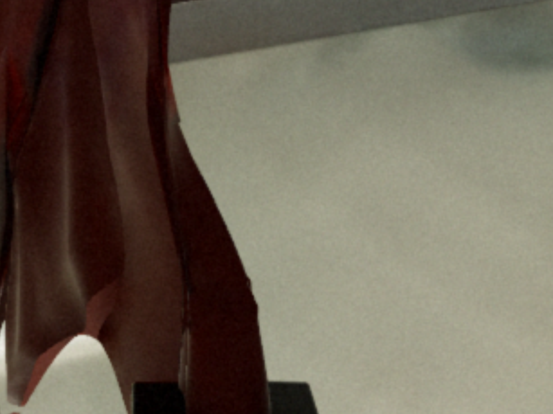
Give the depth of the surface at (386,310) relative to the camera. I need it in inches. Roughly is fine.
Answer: 22 inches
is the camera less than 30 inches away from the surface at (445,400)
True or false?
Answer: true
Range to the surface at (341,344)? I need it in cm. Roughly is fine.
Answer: 57 centimetres
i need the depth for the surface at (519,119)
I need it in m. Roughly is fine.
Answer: 0.53 metres
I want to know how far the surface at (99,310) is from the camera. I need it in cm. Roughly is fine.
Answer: 21 centimetres
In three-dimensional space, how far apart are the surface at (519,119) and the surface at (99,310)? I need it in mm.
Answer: 347 millimetres
